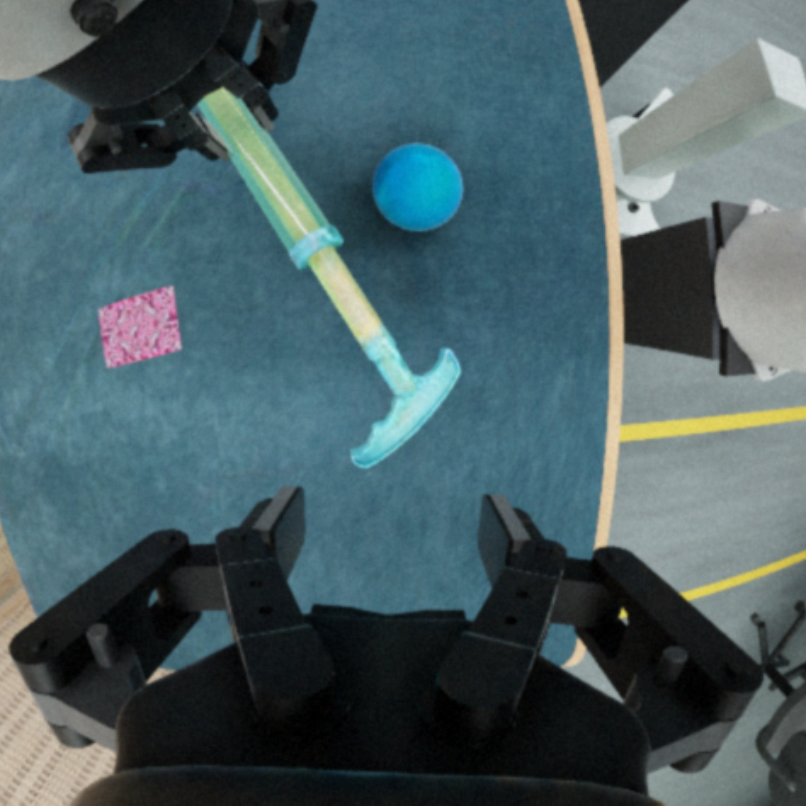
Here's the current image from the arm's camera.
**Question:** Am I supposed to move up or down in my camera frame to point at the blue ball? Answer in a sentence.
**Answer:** Per the wrist feed, pointing the jaws at the blue ball needs a move up.

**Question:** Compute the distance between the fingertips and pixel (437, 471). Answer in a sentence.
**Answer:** The separation between the fingertips and pixel (437, 471) measures 225 mm.

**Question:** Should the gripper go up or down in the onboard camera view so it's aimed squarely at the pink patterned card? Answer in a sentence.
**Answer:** Aiming the end effector at the pink patterned card requires, in the camera image, a move up.

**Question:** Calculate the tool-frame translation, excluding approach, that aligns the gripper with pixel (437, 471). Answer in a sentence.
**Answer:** To center pixel (437, 471) on the tool axis, the gripper moves 35 mm right and 58 mm down.

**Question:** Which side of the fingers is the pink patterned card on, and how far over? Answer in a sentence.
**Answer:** The horizontal offset in the image from the tool tip to the pink patterned card is 211 mm left.

